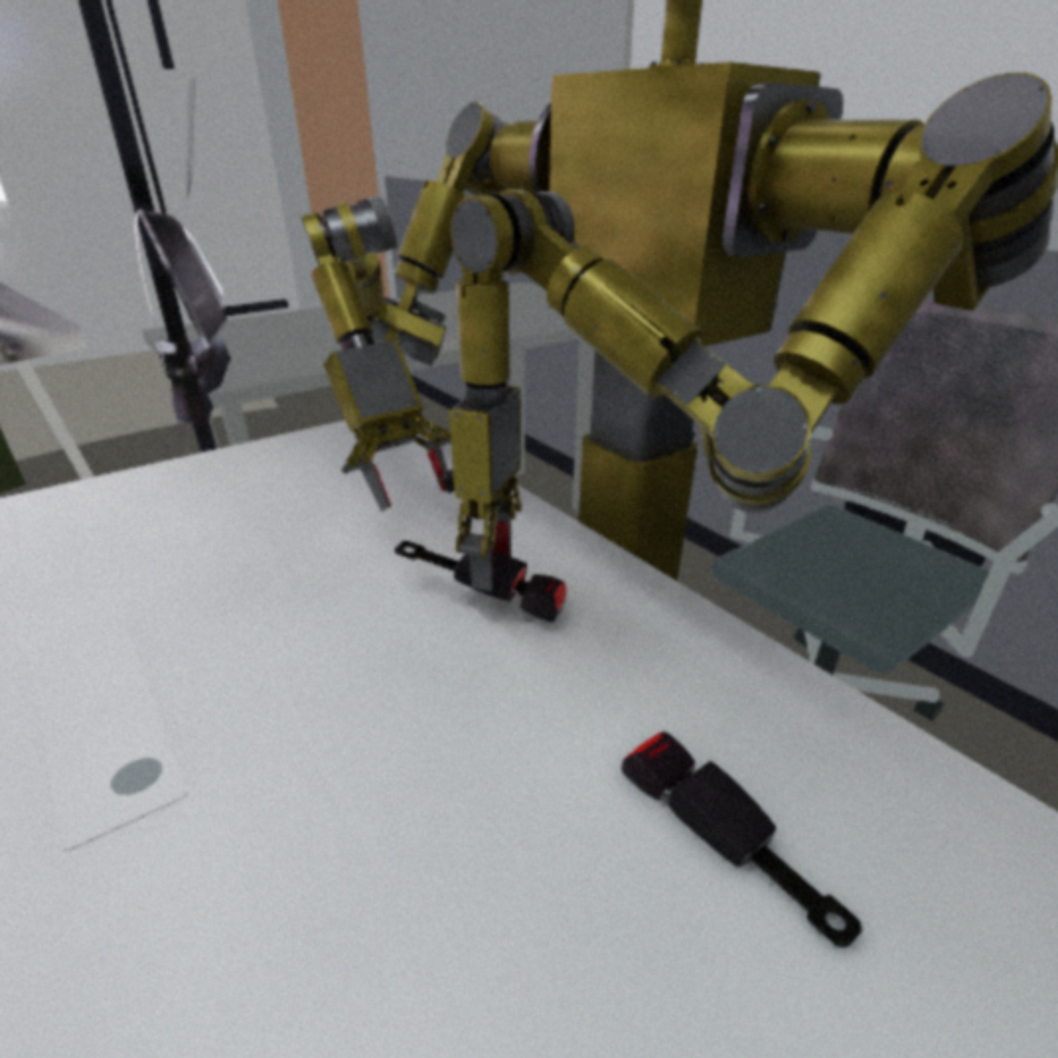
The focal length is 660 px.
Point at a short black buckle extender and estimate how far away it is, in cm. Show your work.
Location: (652, 762)
Opposite edges: (636, 787), (680, 743)
Apparent size = √((680 - 636)² + (787 - 743)²) = 62 px
True size ≈ 5.5 cm
Distance = focal length · true size / apparent size = 660 · 5.5 / 62 = 58.5 cm
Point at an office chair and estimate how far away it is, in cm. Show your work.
Location: (883, 583)
Opposite edges: (809, 654), (1026, 314)
Apparent size = √((1026 - 809)² + (654 - 314)²) = 403 px
True size ≈ 88.1 cm
Distance = focal length · true size / apparent size = 660 · 88.1 / 403 = 144.3 cm
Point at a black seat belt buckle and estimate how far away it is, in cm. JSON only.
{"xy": [719, 824], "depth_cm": 52.1}
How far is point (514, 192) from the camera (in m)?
0.588
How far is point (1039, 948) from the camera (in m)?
0.472
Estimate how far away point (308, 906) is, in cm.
49.1
